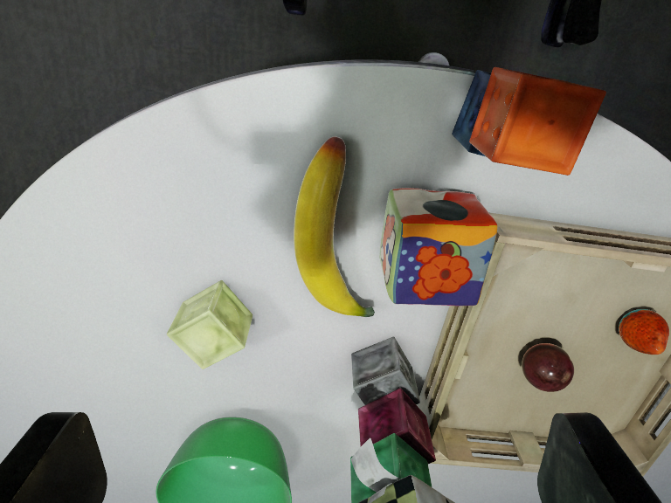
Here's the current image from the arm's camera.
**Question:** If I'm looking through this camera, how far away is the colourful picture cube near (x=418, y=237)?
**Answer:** 33.9 centimeters

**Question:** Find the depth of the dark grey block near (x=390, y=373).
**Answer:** 44.2 centimeters

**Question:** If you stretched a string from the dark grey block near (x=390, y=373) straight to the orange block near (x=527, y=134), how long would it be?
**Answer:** 26.7 centimeters

